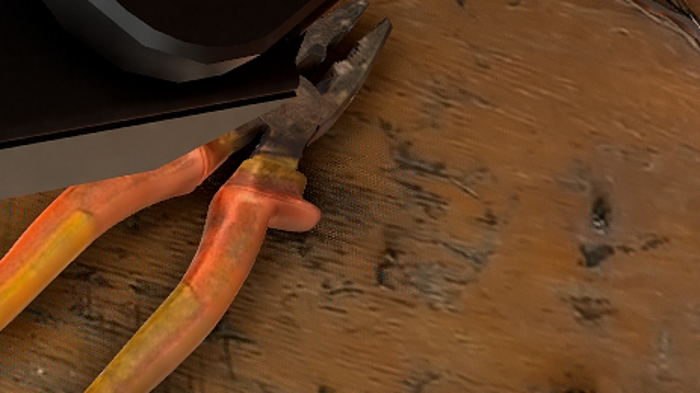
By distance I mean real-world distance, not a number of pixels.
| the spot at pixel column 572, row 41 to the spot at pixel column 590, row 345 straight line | 5 inches |
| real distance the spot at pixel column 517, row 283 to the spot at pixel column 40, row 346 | 7 inches |
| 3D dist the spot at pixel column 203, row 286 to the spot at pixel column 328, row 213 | 3 inches |
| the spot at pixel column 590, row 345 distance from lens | 43 inches |
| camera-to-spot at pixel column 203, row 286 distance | 40 inches |
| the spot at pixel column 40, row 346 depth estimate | 40 inches |
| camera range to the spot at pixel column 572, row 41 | 46 inches |
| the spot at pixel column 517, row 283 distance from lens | 43 inches |
